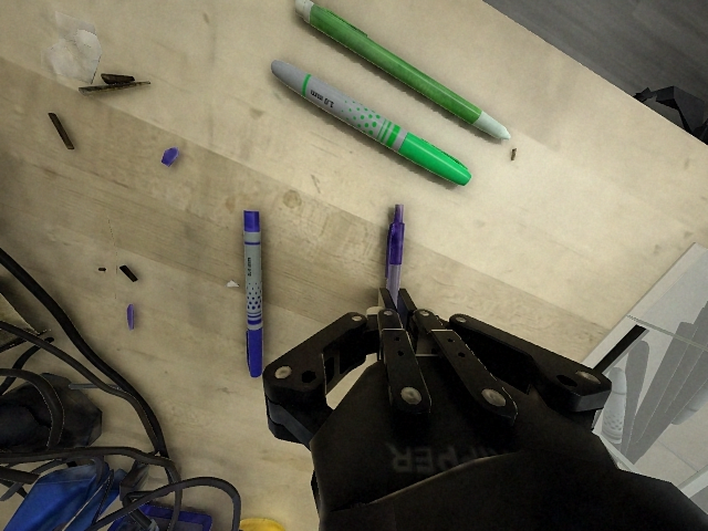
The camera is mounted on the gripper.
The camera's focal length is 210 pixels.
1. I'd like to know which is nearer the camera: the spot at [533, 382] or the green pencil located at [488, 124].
spot at [533, 382]
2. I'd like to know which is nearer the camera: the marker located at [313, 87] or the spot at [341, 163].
marker located at [313, 87]
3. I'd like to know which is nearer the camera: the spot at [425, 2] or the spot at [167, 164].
spot at [425, 2]
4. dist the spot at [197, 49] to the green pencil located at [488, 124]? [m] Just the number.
0.179
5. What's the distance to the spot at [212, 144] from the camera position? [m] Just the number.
0.136
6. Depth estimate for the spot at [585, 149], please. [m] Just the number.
0.138
